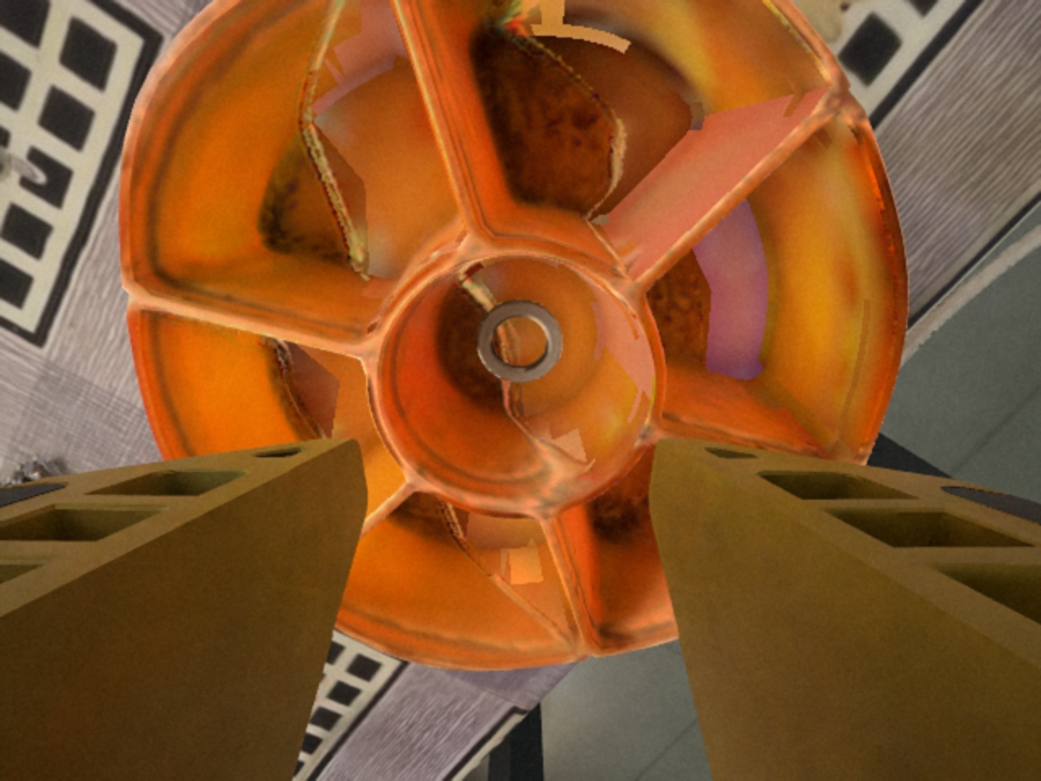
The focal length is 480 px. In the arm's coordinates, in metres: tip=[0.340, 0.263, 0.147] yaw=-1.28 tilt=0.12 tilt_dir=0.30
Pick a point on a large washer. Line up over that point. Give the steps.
Large washer: pixel (553, 344)
Where the gripper would land: (512, 331)
Error right in the picture ≈ 0.015 m
Error up in the picture ≈ -0.003 m
Picture right, in the arm's axes = (cos(yaw), sin(yaw)) = (cos(-1.28), sin(-1.28)) = (0.287, -0.958)
Picture up, in the arm's axes = (-sin(yaw), cos(yaw)) = (0.958, 0.287)
Move = error right * picture right + error up * picture up = 0.015 * (0.287, -0.958) + (-0.003) * (0.958, 0.287) = (0.001, -0.015) m
New position = tip + move = (0.340, 0.263) + (0.001, -0.015) = (0.341, 0.248) m
Distance to move = sqrt(0.001^2 + (-0.015)^2) = 0.015 m
Lined up before the move (within 0.02 m)? 0.015 < 0.02, so yes
